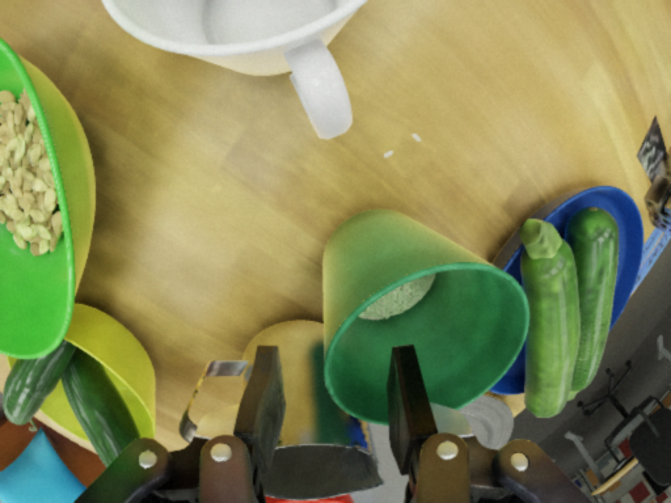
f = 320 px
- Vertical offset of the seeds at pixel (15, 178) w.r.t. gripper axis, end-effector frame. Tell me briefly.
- You need 7.4cm up.
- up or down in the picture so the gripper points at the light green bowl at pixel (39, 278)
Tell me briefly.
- Up, in the image.
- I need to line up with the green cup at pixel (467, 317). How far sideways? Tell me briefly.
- Looks like 6.0cm right.
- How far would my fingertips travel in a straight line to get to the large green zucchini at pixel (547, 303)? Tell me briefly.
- My estimate: 12.7cm.
